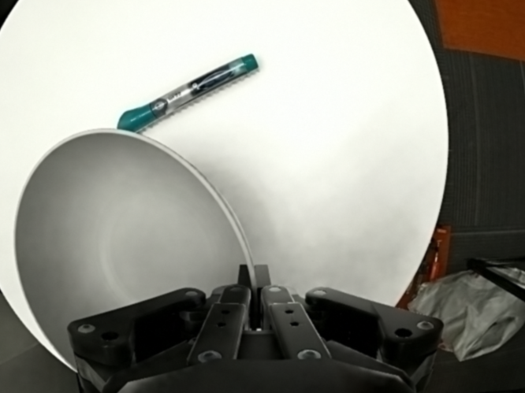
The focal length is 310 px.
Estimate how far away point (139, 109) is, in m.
0.252
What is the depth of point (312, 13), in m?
0.242
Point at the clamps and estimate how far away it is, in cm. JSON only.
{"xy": [423, 268], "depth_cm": 84.8}
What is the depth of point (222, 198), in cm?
14.7
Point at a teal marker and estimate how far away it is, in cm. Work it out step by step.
Pixel: (192, 89)
Endpoints: (152, 110), (256, 59)
Apparent size = √((256 - 152)² + (110 - 59)²) = 116 px
Actual size ≈ 9.6 cm
Depth = focal length × actual size / apparent size = 310 × 9.6 / 116 = 25.7 cm
